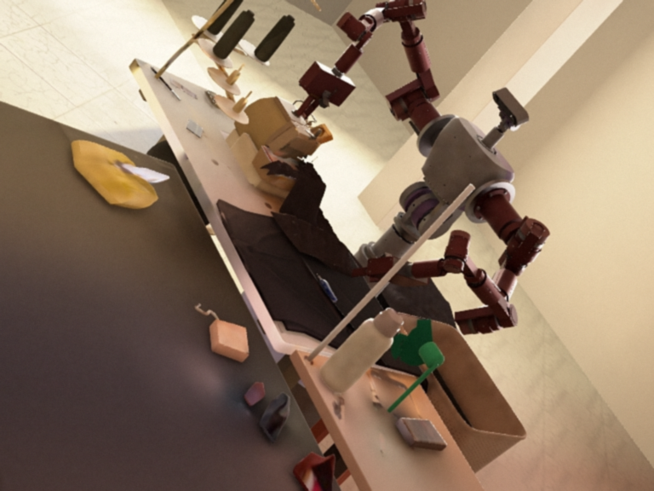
The peach rectangular block @ x=230, y=340 — depth (m)? 2.57 m
I want to know how far the yellow bag @ x=112, y=184 is from the camera. Give it in m. 2.74 m
Could you check if the point at x=43, y=185 is closer to the camera than 4.7 m? Yes or no? Yes
distance camera the white pointed scrap @ x=154, y=176
Give it in m. 2.89 m
closer one? the point at x=148, y=482 / the grey-brown box @ x=424, y=434 The point at x=148, y=482
From the camera, how far is the cream bottle @ x=370, y=349 (m)? 2.67 m
how far away is the point at x=540, y=245 from the camera in this shot
Give it in m. 3.36 m
